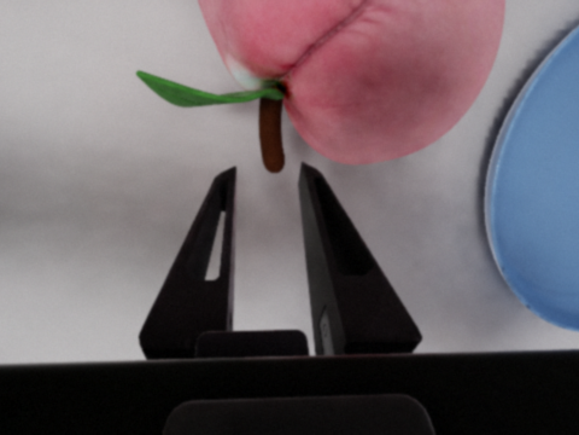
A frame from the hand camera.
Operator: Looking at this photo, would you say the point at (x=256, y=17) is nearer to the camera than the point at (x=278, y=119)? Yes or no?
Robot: Yes
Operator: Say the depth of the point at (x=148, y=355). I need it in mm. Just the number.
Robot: 63
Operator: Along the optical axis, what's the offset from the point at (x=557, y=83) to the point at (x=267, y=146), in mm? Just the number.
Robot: -79
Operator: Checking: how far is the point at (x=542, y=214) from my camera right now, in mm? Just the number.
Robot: 232
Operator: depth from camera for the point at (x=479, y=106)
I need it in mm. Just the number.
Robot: 207
